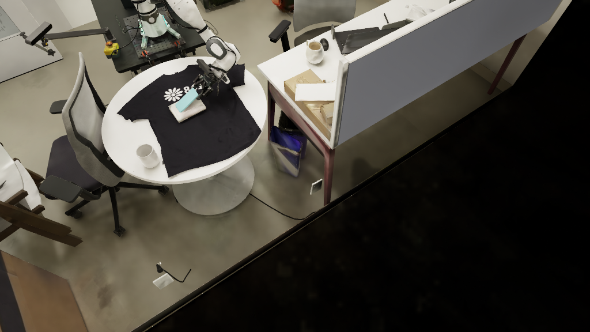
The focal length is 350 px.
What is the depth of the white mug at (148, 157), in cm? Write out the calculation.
Physical size ≈ 12.8 cm
Edge pixels: (140, 144), (154, 166)
Size in pixels = sqrt((154 - 140)^2 + (166 - 144)^2) = 26 px
Distance = focal length * physical size / size in pixels = 350 * 12.8 / 26 = 172.3 cm
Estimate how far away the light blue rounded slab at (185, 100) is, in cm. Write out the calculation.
Physical size ≈ 14.0 cm
Edge pixels: (177, 109), (195, 91)
Size in pixels = sqrt((195 - 177)^2 + (109 - 91)^2) = 25 px
Distance = focal length * physical size / size in pixels = 350 * 14.0 / 25 = 196.0 cm
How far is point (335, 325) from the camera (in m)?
2.007
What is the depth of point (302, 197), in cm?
246.1
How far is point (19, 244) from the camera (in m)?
2.314
